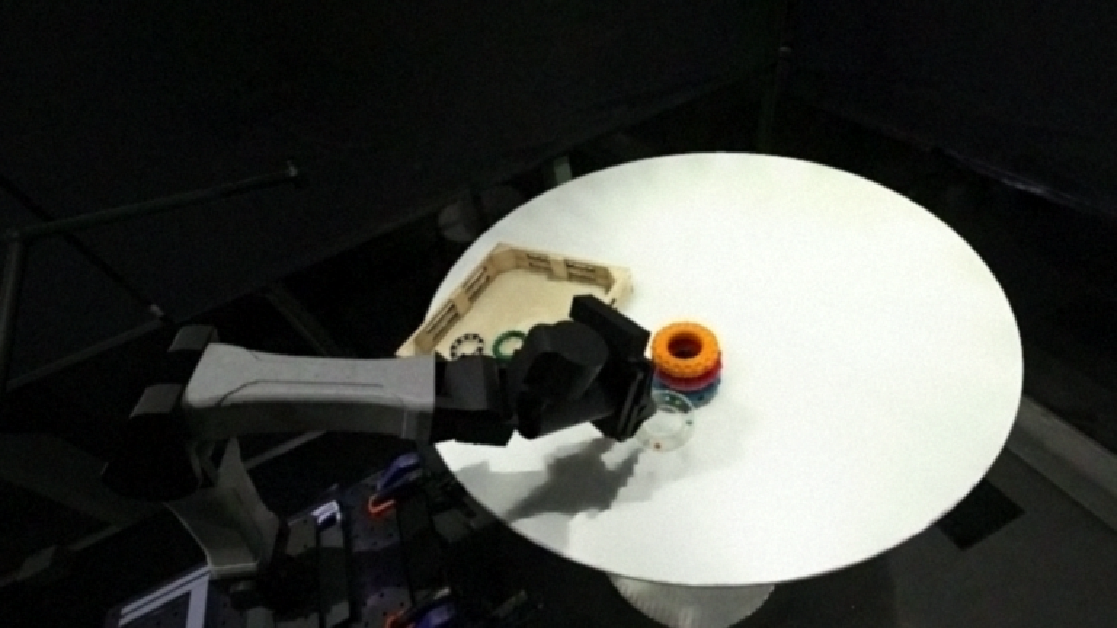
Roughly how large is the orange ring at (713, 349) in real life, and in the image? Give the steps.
True size ≈ 8.7 cm
Edges: (651, 348), (719, 348)
Apparent size = 719 - 651 = 68 px
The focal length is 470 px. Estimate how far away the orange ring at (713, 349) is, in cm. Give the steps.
Distance from the camera = focal length · true size / apparent size = 470 · 8.7 / 68 = 60.1 cm
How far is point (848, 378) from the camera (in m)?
0.626
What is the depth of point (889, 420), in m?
0.576
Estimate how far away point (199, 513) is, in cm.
45.3
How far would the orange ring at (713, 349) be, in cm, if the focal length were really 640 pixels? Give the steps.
Distance from the camera = focal length · true size / apparent size = 640 · 8.7 / 68 = 81.9 cm
